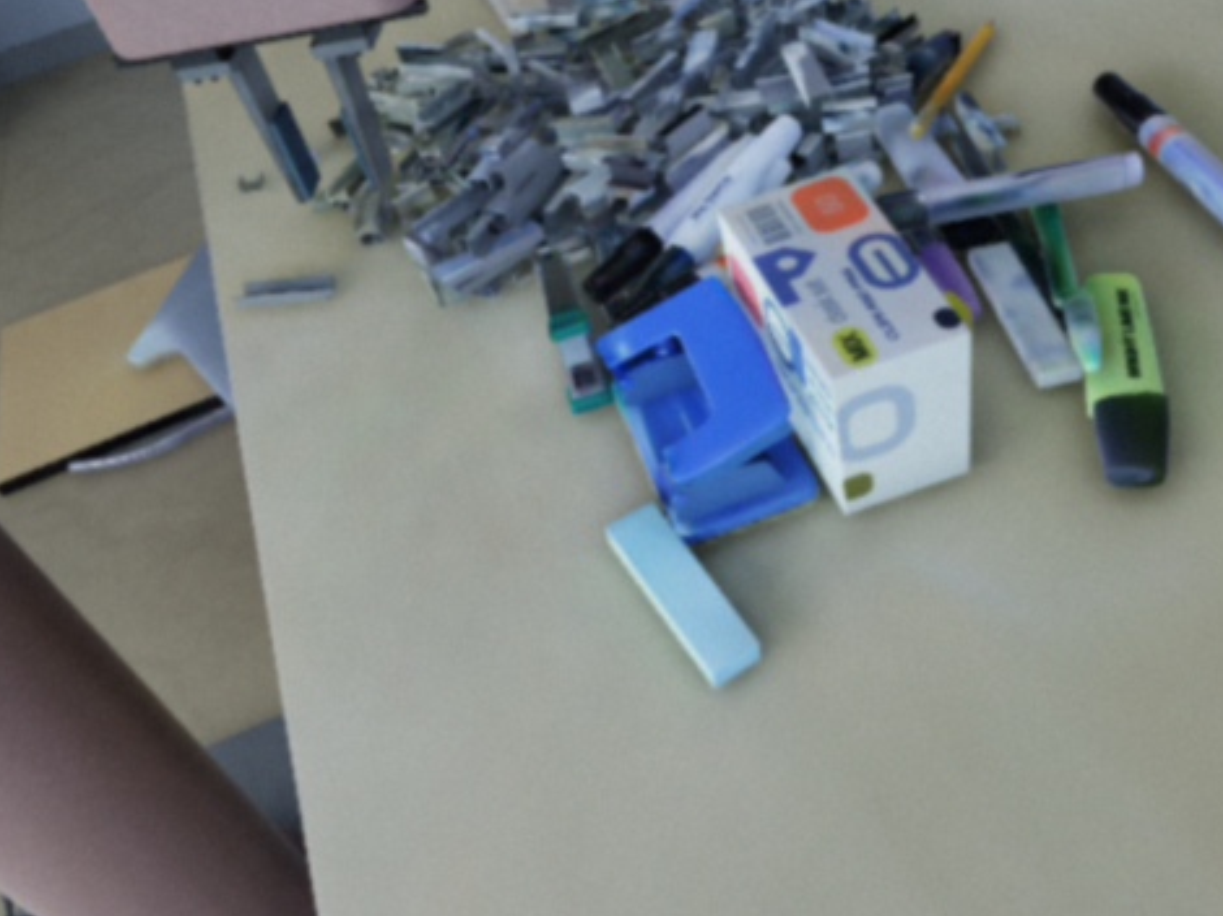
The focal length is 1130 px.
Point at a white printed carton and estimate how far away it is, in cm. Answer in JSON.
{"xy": [880, 321], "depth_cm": 36.3}
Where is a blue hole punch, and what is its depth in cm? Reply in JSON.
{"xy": [677, 383], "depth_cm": 44.6}
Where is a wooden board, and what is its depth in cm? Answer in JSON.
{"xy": [79, 389], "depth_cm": 183.6}
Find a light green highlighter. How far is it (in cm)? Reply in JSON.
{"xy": [1135, 370], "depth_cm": 39.8}
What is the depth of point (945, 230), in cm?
48.3
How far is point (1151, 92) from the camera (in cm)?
54.7
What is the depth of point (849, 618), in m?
0.37
